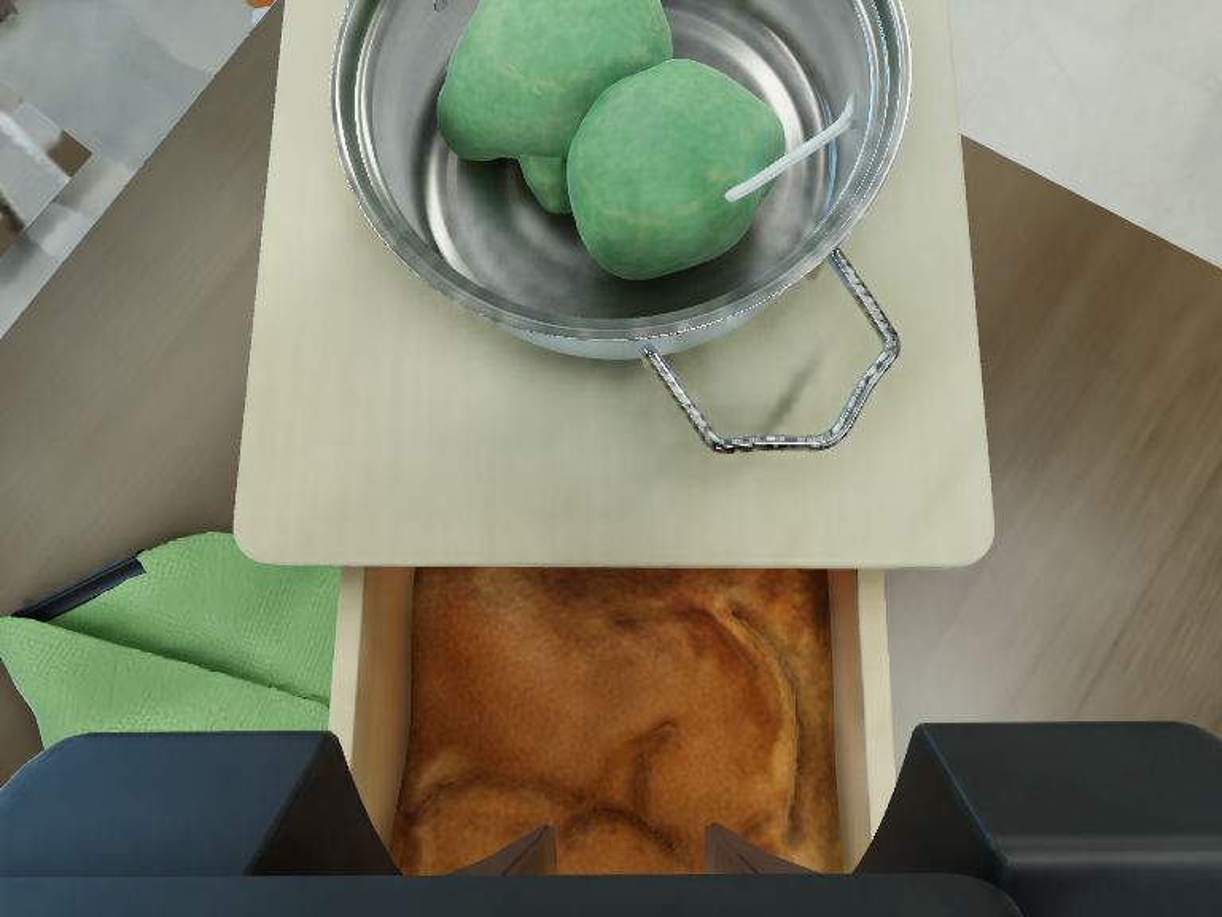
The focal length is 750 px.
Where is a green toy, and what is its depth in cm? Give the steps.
Pixel: (559, 107)
Edges: (453, 51), (765, 198)
Apparent size = sqrt((765 - 453)^2 + (198 - 51)^2) = 345 px
Physical size: about 6.2 cm
Distance = focal length * physical size / apparent size = 750 * 6.2 / 345 = 13.5 cm
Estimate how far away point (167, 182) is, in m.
0.289
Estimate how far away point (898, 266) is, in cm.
14.9
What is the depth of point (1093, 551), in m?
0.242
